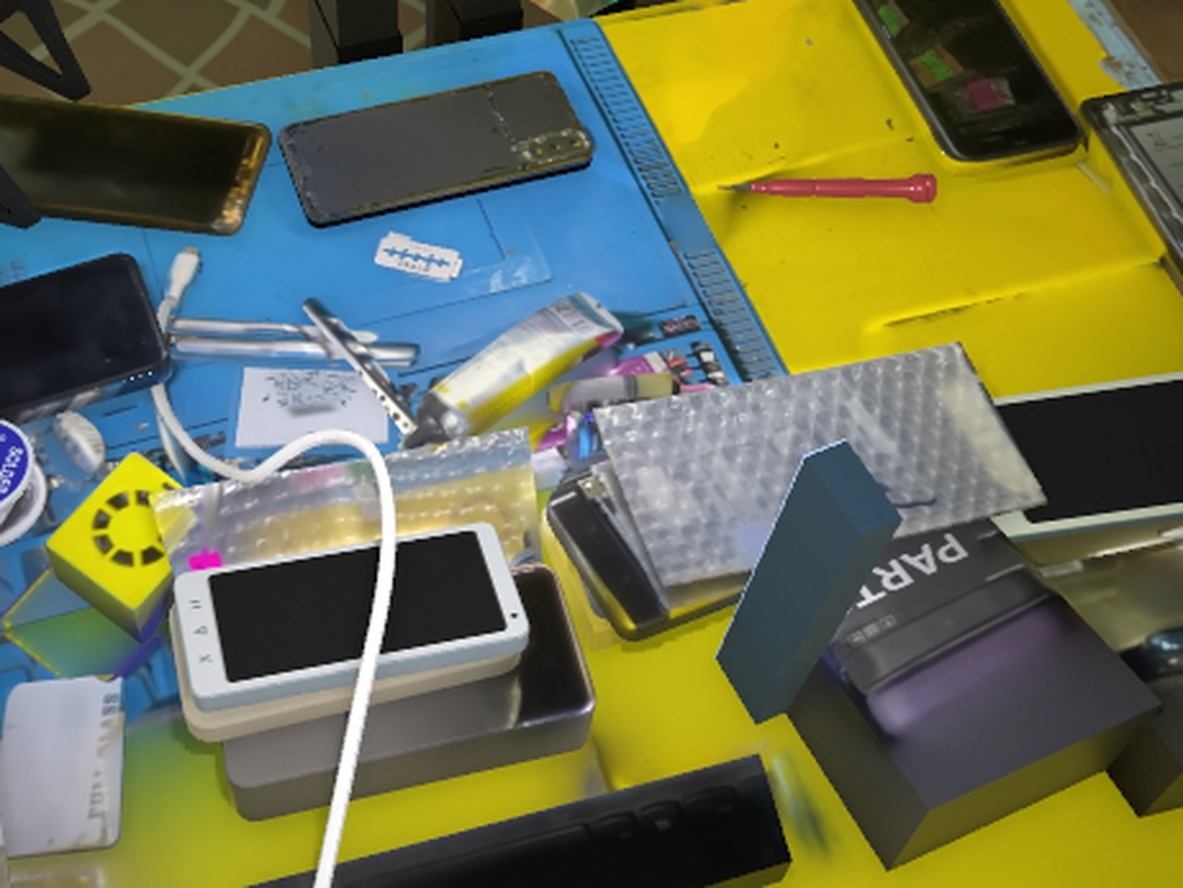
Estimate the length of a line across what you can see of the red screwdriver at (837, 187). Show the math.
True size ≈ 11.7 cm
Edge pixels: (718, 187), (936, 187)
Apparent size = 936 - 718 = 218 px
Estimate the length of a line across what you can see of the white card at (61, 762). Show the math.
True size ≈ 7.7 cm
Edge pixels: (61, 680), (61, 854)
Apparent size = 854 - 680 = 174 px
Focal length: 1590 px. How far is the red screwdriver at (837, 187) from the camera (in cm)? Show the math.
Depth = focal length · true size / apparent size = 1590 · 11.7 / 218 = 85.3 cm
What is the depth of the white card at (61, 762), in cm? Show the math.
Depth = focal length · true size / apparent size = 1590 · 7.7 / 174 = 70.4 cm
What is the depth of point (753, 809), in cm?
65.1
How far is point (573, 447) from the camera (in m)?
0.768
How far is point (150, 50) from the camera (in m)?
2.008
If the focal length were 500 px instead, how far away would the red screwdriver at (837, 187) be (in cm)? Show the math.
Depth = focal length · true size / apparent size = 500 · 11.7 / 218 = 26.8 cm
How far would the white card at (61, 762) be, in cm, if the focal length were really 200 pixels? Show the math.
Depth = focal length · true size / apparent size = 200 · 7.7 / 174 = 8.9 cm
